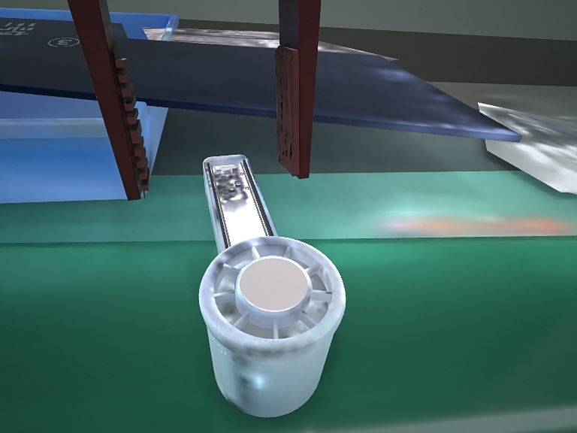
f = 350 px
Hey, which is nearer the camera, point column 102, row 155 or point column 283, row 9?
Point column 283, row 9.
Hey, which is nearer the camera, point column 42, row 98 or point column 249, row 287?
Point column 249, row 287.
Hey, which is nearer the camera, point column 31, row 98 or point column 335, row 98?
Point column 335, row 98.
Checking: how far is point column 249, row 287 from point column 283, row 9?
99 millimeters.
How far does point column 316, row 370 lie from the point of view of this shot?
139 millimeters.
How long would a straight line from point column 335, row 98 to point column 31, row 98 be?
314 millimeters.
